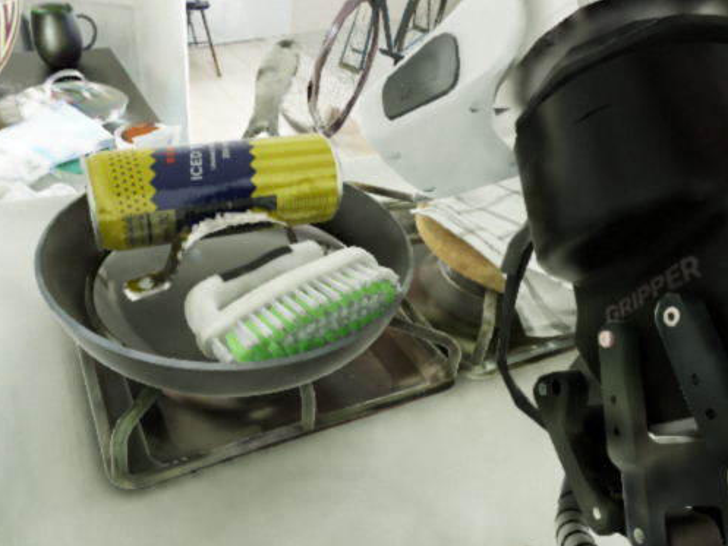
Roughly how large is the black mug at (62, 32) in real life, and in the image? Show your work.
Actual size ≈ 13.8 cm
Edges: (31, 32), (98, 32)
Size in the image = 98 - 31 = 67 px
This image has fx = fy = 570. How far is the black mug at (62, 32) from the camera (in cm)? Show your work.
Depth = focal length × actual size / size in the image = 570 × 13.8 / 67 = 117.4 cm
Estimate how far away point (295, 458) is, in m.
0.30
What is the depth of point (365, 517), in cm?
27.9
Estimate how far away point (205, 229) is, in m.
0.30
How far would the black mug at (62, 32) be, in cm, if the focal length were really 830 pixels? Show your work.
Depth = focal length × actual size / size in the image = 830 × 13.8 / 67 = 171.0 cm
